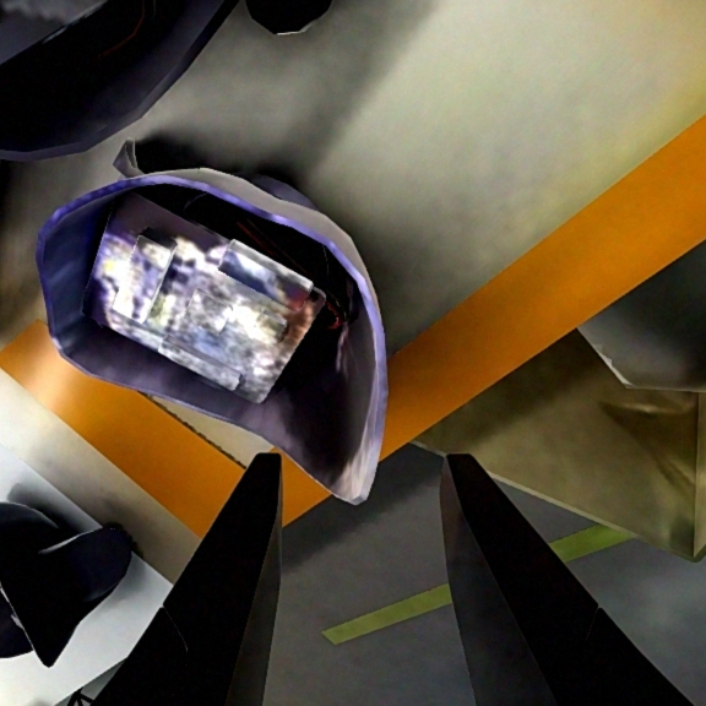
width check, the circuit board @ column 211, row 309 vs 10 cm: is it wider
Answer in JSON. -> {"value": false}
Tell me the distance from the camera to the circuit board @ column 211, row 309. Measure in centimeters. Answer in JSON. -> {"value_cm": 17.0}
